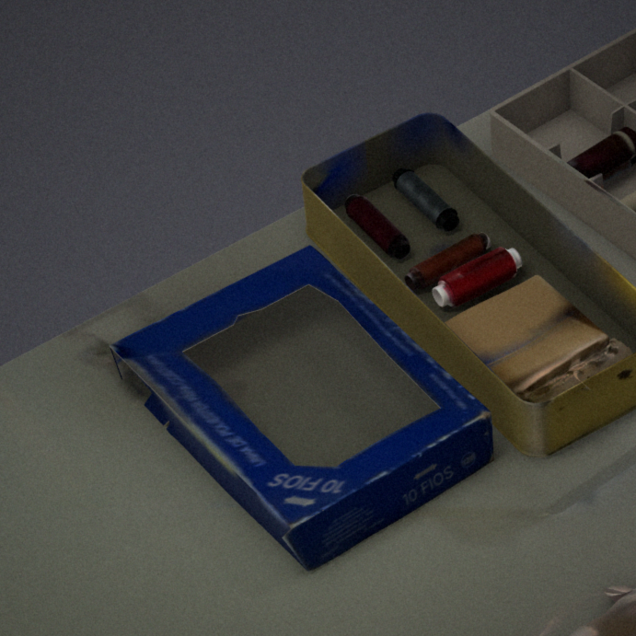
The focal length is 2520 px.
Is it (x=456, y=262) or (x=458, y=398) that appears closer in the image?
(x=458, y=398)

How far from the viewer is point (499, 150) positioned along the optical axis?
164.2 centimetres

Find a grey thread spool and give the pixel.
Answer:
[437,213]

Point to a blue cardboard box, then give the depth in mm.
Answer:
(380,420), 1436 mm

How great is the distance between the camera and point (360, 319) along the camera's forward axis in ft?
4.915

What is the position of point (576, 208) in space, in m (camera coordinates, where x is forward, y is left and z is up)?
(1.596, -0.164, 0.069)

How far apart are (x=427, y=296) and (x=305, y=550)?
22.9 centimetres

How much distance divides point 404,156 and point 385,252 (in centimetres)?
7.9

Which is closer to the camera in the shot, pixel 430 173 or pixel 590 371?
pixel 590 371

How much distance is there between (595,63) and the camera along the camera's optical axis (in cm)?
167.0

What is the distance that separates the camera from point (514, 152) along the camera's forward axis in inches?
64.08

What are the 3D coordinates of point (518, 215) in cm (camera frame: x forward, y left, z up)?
(158.2, -12.6, 6.4)

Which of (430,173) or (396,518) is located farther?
(430,173)

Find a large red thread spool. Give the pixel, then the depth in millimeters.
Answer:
(452, 283), 1535 millimeters

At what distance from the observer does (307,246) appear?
5.089 ft

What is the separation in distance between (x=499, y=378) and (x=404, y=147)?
0.802 feet

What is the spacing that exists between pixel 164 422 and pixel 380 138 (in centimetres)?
25.0

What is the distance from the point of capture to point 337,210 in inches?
63.97

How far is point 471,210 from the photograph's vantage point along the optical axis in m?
1.614

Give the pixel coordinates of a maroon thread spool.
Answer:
[372,214]

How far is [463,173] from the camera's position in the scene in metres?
1.627
